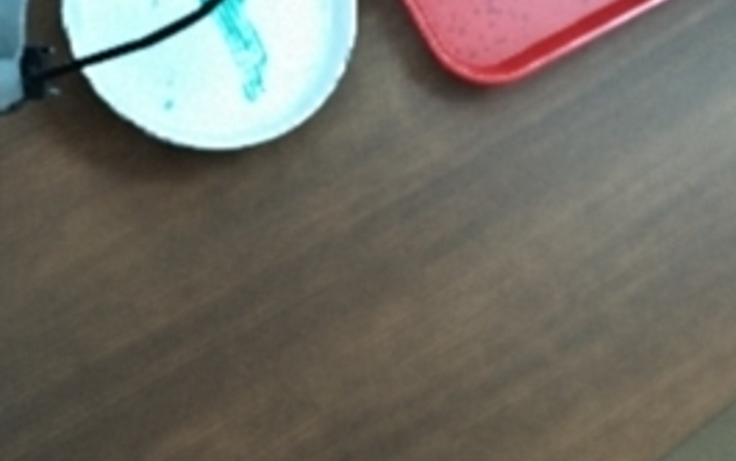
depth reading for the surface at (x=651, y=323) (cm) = 74.8
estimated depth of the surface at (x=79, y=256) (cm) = 63.7
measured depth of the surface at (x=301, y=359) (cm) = 67.4
